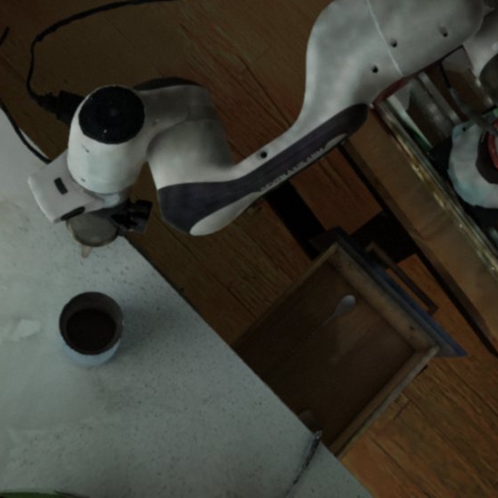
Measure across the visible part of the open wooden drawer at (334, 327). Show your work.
Real size ≈ 27.1 cm
Edges: (291, 282), (399, 394)
Apparent size = √((399 − 291)² + (394 − 282)²) = 156 px
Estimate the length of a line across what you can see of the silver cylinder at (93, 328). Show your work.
Real size ≈ 8.0 cm
Edges: (59, 328), (123, 328)
Apparent size = 123 − 59 = 64 px
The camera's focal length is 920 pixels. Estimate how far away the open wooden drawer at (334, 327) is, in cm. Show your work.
Depth = focal length × real size / apparent size = 920 × 27.1 / 156 = 159.8 cm
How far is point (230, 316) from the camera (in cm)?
228.6
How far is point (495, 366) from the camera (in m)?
2.384
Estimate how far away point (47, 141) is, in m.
2.305
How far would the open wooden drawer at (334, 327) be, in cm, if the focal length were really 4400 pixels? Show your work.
Depth = focal length × real size / apparent size = 4400 × 27.1 / 156 = 764.4 cm
